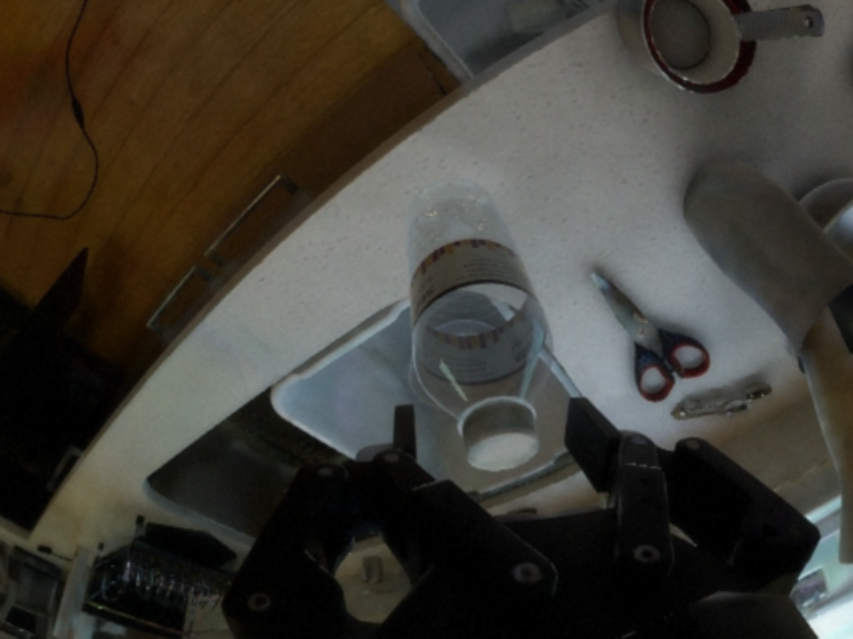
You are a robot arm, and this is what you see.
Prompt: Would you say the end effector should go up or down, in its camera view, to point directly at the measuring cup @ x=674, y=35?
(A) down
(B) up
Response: B

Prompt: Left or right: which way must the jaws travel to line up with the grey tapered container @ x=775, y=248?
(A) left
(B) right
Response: B

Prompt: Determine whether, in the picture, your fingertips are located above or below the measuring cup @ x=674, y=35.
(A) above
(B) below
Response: B

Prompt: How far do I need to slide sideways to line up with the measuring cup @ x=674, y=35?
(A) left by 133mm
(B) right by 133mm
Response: B

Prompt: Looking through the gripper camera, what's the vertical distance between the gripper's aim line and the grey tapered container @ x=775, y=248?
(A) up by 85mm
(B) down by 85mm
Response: A

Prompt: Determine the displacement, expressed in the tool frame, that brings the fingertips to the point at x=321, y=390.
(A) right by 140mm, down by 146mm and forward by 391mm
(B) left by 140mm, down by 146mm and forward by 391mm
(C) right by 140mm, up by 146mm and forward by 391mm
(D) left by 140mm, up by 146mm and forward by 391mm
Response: B

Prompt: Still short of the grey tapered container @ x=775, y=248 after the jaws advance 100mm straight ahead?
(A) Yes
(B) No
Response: B

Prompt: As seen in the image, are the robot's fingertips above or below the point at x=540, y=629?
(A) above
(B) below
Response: A

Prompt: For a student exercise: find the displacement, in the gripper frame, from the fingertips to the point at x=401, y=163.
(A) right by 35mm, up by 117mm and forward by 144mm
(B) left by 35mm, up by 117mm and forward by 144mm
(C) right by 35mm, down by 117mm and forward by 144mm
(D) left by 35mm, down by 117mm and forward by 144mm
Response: B

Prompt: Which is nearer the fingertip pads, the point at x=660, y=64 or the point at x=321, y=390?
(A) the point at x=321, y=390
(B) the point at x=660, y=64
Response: B

